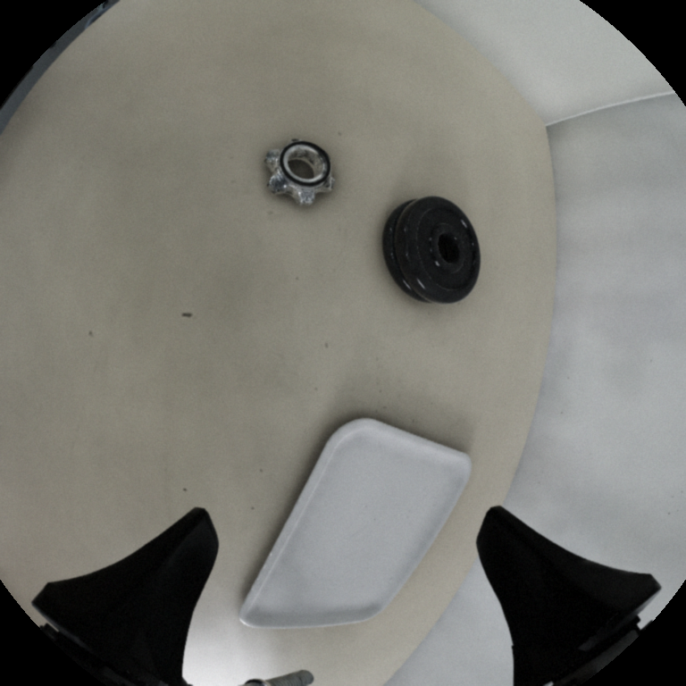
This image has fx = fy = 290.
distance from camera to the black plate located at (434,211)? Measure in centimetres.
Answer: 20.9
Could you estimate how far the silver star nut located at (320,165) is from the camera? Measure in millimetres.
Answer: 179
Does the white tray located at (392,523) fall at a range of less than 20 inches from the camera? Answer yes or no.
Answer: Yes
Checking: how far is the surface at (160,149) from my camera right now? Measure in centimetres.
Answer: 13.8
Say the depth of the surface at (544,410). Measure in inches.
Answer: 14.1
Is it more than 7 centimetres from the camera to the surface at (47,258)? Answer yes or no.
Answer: Yes
